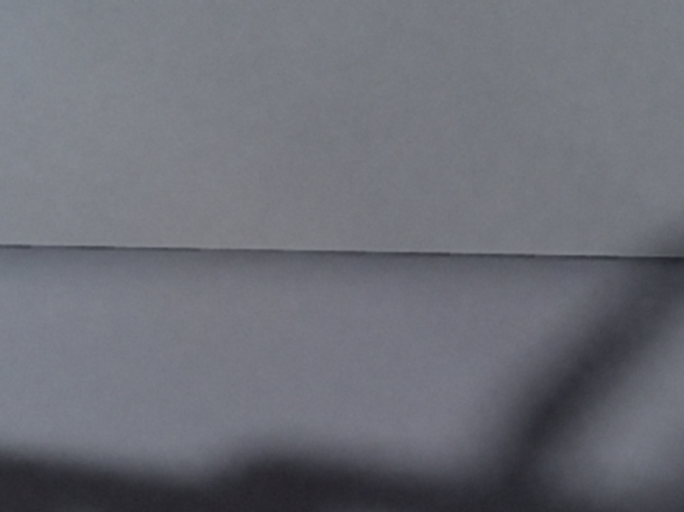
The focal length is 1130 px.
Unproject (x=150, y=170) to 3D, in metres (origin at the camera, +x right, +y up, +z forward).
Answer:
(-0.016, 0.007, 0.093)

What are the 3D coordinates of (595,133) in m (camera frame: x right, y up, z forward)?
(0.021, 0.010, 0.098)

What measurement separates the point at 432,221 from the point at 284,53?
0.019m

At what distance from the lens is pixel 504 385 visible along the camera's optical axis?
107 millimetres

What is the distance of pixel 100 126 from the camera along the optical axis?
0.092 meters

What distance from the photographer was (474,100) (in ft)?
0.315

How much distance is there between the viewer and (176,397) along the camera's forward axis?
104 mm

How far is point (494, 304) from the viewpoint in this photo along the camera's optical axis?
4.18 inches

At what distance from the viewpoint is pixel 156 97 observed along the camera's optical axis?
0.303 ft

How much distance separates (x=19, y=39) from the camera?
9.0cm

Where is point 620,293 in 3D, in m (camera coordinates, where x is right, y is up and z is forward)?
(0.025, -0.003, 0.107)

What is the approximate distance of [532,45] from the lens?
96 millimetres

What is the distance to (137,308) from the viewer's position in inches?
4.01

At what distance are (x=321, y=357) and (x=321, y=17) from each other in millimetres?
31
